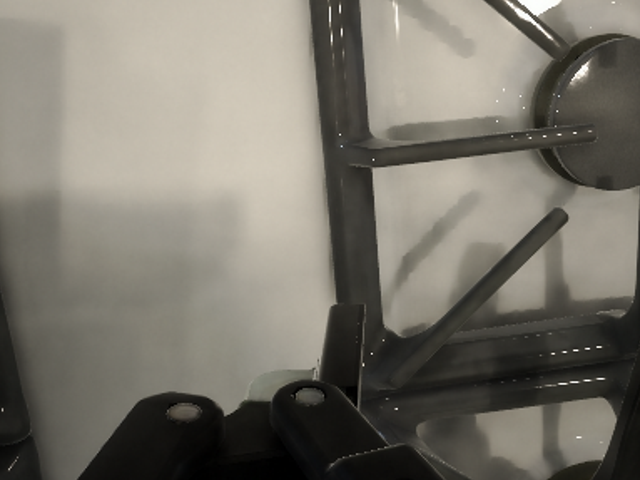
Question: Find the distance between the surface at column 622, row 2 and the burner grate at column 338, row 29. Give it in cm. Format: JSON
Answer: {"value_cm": 14.3}

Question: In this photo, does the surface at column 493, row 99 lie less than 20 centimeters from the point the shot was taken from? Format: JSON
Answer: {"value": false}

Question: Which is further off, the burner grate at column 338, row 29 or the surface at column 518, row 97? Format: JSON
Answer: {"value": "surface at column 518, row 97"}

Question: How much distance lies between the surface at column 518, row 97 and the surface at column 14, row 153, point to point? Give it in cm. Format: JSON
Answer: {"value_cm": 22.0}

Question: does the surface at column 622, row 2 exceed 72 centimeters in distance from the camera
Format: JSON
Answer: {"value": false}

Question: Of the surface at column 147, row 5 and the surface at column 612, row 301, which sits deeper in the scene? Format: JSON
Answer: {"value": "surface at column 612, row 301"}

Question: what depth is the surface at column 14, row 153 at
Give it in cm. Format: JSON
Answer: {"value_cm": 31.7}

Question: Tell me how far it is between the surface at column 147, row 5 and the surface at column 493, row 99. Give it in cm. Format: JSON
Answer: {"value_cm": 16.1}

